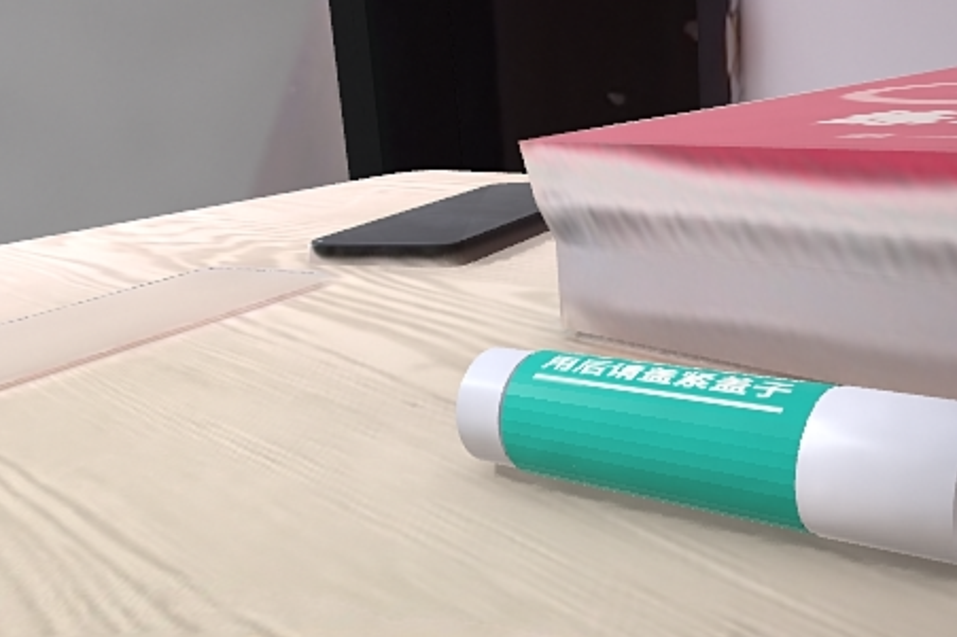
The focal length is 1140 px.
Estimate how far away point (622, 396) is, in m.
0.205
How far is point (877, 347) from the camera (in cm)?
24.9
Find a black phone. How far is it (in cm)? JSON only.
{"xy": [446, 234], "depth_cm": 47.6}
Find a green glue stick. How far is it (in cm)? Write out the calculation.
Pixel: (792, 463)
Opposite edges: (777, 526), (806, 382)
Apparent size = sqrt((806 - 777)^2 + (526 - 382)^2) = 147 px
Actual size: about 2.4 cm
Distance from the camera = focal length * actual size / apparent size = 1140 * 2.4 / 147 = 18.6 cm
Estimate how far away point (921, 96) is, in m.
0.325
